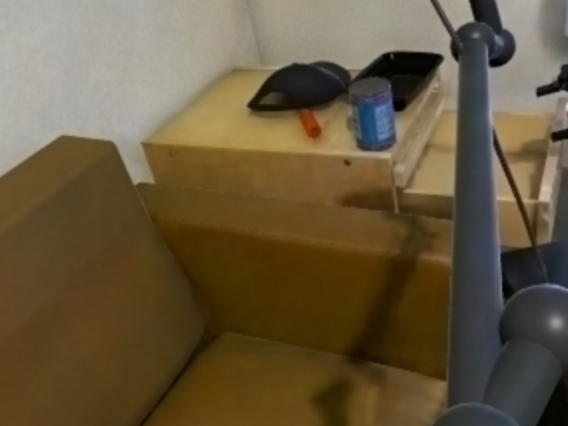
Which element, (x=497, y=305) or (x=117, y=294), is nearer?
(x=497, y=305)

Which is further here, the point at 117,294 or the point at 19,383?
the point at 117,294

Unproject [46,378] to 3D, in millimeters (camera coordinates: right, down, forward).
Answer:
(-356, 247, 961)

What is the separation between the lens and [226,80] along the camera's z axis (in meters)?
1.545

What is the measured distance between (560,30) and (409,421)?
2.858 feet

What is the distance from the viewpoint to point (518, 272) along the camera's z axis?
78.6cm

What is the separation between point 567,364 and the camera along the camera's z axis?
195mm

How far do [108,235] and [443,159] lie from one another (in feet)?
2.482

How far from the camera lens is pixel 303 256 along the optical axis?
3.397ft

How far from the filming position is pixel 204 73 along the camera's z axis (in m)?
1.498

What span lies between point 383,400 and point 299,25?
974 millimetres

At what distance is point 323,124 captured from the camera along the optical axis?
4.110 feet

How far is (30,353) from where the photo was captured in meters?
0.942

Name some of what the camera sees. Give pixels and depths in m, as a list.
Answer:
- dark navy cap [313, 86]: 1.263 m
- blue can [362, 96]: 1.064 m

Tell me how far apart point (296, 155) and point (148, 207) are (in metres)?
0.296

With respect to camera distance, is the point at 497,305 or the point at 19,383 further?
the point at 19,383

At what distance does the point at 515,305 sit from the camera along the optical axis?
205mm

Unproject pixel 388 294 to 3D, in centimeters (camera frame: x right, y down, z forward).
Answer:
(16.8, 13.0, 99.6)
